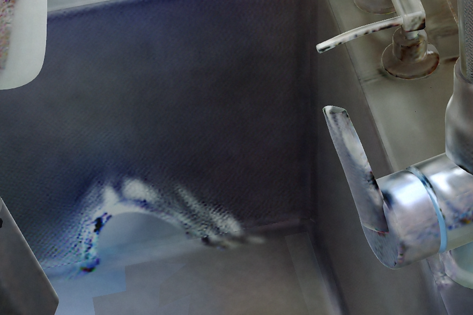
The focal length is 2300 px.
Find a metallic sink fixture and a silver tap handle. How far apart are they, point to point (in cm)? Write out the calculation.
Metallic sink fixture: pixel (423, 61), depth ≈ 133.3 cm
Silver tap handle: pixel (403, 207), depth ≈ 114.2 cm
Offset across the image ≈ 9.1 cm
Depth offset = 133.3 − 114.2 = 19.1 cm
Distance = √(offset across the image² + depth offset²) = √(9.1² + 19.1²) = 21.2 cm
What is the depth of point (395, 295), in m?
1.326
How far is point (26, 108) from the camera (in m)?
1.440
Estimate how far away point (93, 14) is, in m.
1.405
